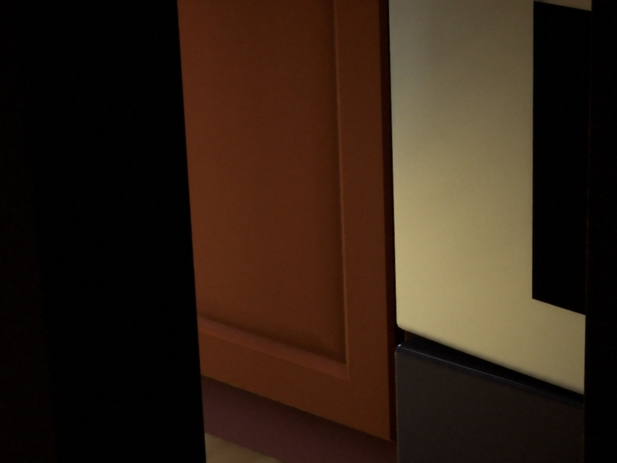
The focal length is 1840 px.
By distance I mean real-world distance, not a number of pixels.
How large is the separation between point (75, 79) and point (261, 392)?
832 millimetres

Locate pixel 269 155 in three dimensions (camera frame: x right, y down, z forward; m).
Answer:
(-0.029, -0.058, 1.390)

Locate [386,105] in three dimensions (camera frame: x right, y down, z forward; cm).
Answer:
(5.5, -8.9, 130.0)

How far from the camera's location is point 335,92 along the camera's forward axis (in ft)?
4.387

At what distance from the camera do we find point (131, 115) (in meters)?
0.690

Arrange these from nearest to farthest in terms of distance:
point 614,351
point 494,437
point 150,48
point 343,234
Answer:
point 614,351 → point 150,48 → point 494,437 → point 343,234

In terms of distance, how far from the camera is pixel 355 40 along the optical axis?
51.09 inches

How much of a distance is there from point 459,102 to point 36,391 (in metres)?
0.567

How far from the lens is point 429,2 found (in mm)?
1200

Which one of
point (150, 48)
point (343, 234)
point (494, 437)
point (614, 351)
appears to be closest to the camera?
point (614, 351)

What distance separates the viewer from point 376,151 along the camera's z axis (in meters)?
1.316

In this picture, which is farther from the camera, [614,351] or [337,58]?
[337,58]

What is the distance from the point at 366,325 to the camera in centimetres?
137.6

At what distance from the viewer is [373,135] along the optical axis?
1314 millimetres

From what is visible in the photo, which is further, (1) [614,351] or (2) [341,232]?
(2) [341,232]

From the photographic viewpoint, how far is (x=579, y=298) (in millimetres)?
1179

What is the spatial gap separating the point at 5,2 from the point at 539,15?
1.826ft

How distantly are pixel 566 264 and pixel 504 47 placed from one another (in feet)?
0.472

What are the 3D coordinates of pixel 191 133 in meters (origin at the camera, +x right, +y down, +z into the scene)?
(-0.091, -0.077, 1.439)

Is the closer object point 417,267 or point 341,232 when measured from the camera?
point 417,267

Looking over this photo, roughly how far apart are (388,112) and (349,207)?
0.282 ft

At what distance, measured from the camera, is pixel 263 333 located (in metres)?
1.465

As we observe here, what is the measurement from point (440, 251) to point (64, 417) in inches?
23.37
